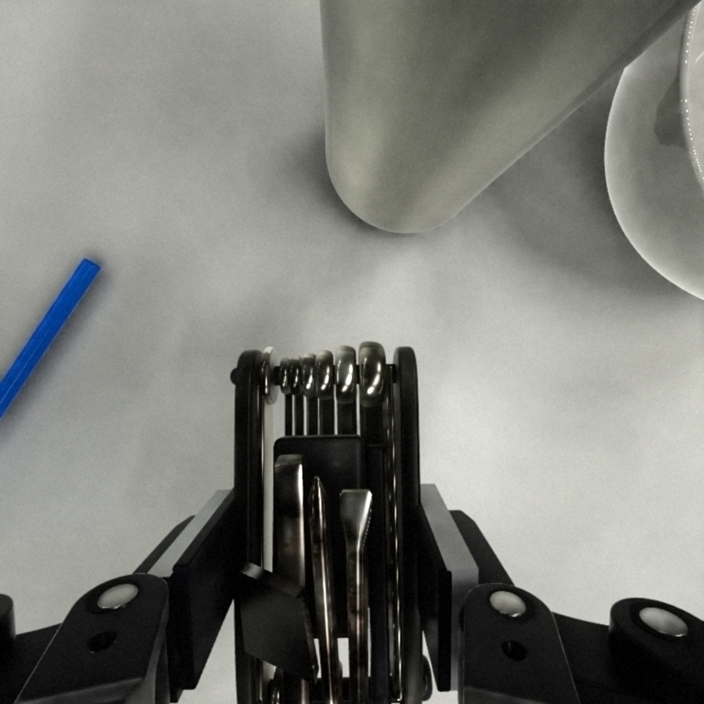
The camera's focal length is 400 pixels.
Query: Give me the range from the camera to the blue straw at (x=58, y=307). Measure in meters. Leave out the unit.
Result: 0.178
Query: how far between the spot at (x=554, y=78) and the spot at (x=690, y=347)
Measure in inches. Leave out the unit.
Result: 7.7
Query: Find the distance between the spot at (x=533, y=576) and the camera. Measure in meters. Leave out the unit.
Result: 0.203
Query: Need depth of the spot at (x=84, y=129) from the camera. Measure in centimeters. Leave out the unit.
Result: 18.0
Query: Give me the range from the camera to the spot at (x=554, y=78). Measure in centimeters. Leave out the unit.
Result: 6.3
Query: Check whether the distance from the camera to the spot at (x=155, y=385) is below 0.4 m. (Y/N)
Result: Y.
